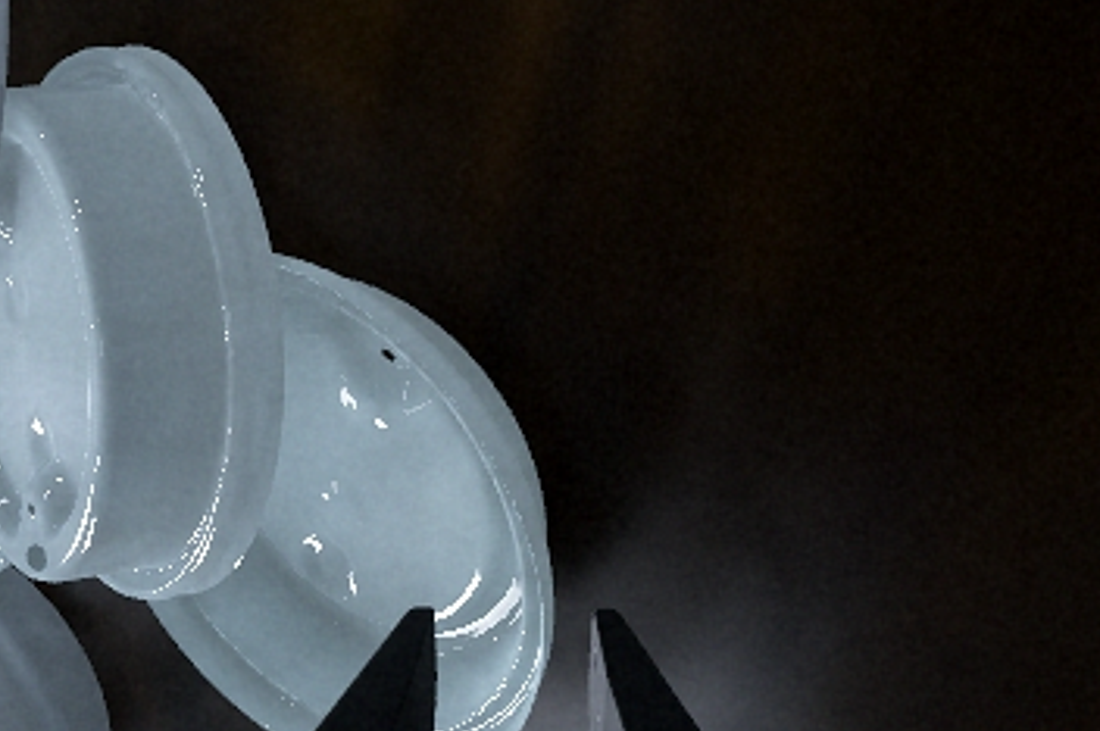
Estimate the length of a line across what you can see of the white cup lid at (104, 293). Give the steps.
Physical span: about 8.7 cm
Edge pixels: (80, 53), (135, 595)
Span in the image = sqrt((135 - 80)^2 + (595 - 53)^2) = 545 px
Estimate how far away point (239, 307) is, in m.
0.103
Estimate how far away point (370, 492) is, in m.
0.136
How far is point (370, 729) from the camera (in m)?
0.071
